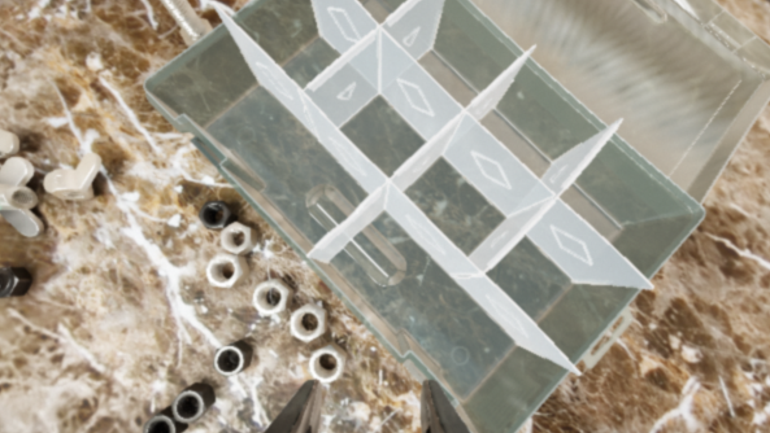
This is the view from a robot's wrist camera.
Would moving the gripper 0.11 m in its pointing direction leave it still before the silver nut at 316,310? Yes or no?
No
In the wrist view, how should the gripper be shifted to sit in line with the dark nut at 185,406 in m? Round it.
0.13 m to the left, then 0.08 m down
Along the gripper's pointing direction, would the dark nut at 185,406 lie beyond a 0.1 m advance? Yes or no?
No
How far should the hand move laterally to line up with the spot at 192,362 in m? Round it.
0.13 m to the left
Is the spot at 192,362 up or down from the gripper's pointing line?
Down
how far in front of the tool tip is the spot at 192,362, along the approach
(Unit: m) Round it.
~0.07 m
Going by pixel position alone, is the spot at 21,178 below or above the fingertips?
Above
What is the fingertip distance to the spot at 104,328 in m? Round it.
~0.22 m
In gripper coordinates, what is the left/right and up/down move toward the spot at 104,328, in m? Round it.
0.20 m to the left, then 0.04 m down
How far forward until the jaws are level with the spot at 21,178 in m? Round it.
~0.12 m
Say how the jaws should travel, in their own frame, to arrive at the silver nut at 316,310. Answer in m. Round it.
0.04 m to the left, then 0.02 m down, then 0.08 m forward
